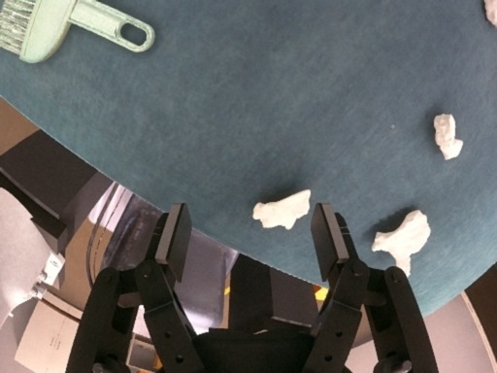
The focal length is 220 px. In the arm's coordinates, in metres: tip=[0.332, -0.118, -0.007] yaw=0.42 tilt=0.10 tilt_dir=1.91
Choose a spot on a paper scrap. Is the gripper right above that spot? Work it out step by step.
Paper scrap: at (287, 207)
Where the gripper would land: (250, 161)
Error right in the image ≈ 0.029 m
Error up in the image ≈ -0.031 m
Image right, in the arm's axes = (cos(yaw), sin(yaw)) = (cos(0.42), sin(0.42)) = (0.913, 0.408)
Image up, in the arm's axes = (-sin(yaw), cos(yaw)) = (-0.408, 0.913)
Move = error right × image right + error up × image up = 0.029 × (0.913, 0.408) + (-0.031) × (-0.408, 0.913) = (0.039, -0.016) m
Goal = tip + move = (0.332, -0.118) + (0.039, -0.016) = (0.371, -0.134) m
Length of the move = √(0.039² + (-0.016)²) = 0.042 m
Lined up (within 0.02 m)? 0.042 ≥ 0.02, so no
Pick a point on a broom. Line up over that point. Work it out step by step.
Broom: at (82, 15)
Where the gripper would land: (250, 161)
Error right in the image ≈ -0.119 m
Error up in the image ≈ 0.130 m
Image right, in the arm's axes = (cos(yaw), sin(yaw)) = (cos(0.42), sin(0.42)) = (0.913, 0.408)
Image up, in the arm's axes = (-sin(yaw), cos(yaw)) = (-0.408, 0.913)
Move = error right × image right + error up × image up = -0.119 × (0.913, 0.408) + 0.130 × (-0.408, 0.913) = (-0.162, 0.070) m
Goal = tip + move = (0.332, -0.118) + (-0.162, 0.070) = (0.170, -0.048) m
Length of the move = √((-0.162)² + 0.070²) = 0.176 m
Lined up before the move (within 0.02 m)? 0.176 ≥ 0.02, so no
